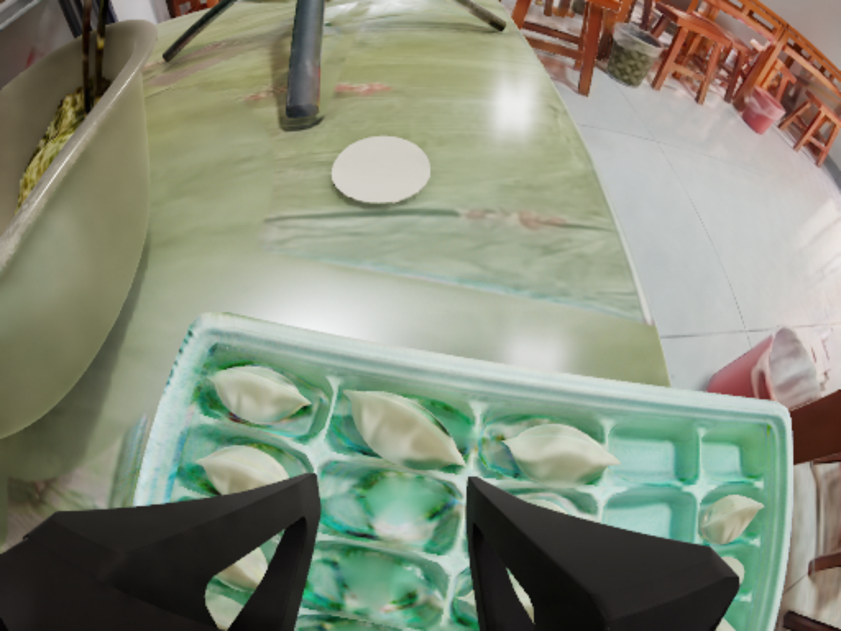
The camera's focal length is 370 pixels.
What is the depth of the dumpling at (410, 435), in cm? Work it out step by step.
True span ≈ 5.1 cm
Endpoints: (351, 406), (466, 463)
Span in pixels = √((466 − 351)² + (463 − 406)²) = 128 px
Distance from the camera = focal length × true span ÷ span in pixels = 370 × 5.1 ÷ 128 = 14.7 cm
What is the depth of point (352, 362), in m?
0.149
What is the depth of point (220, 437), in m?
0.151
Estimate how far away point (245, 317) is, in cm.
14.7
